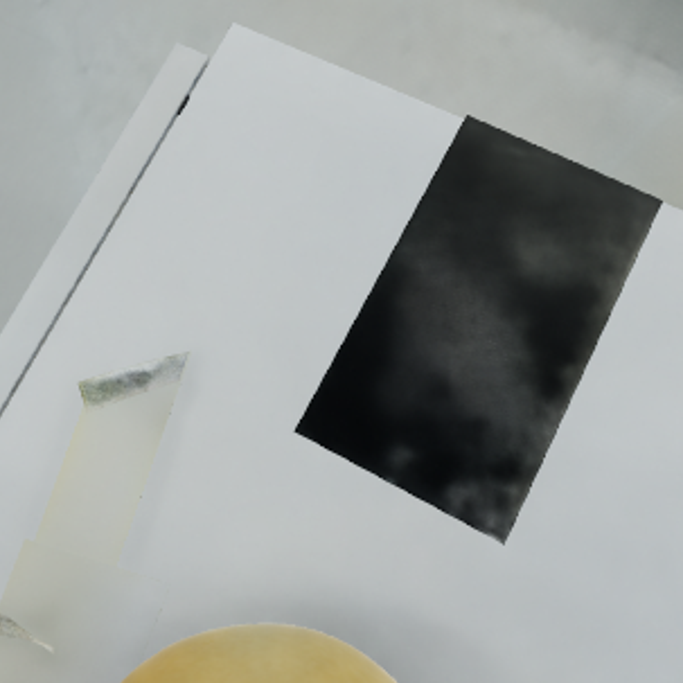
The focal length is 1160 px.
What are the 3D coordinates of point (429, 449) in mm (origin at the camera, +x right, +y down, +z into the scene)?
(18, 23, 244)

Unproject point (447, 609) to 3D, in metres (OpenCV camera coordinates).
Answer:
(0.021, 0.054, 0.232)

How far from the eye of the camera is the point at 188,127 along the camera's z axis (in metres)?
0.266

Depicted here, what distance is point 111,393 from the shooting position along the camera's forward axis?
241mm

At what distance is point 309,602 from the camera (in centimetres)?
23.0

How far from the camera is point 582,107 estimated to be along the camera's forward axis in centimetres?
125.6

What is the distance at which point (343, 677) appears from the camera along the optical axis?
6.90 inches

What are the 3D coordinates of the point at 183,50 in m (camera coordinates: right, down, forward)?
(-0.037, -0.068, 0.271)

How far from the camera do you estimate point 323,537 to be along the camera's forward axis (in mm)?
235

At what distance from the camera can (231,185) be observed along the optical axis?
10.31 inches

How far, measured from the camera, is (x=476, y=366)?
251 millimetres

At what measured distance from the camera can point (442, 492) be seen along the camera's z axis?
240mm
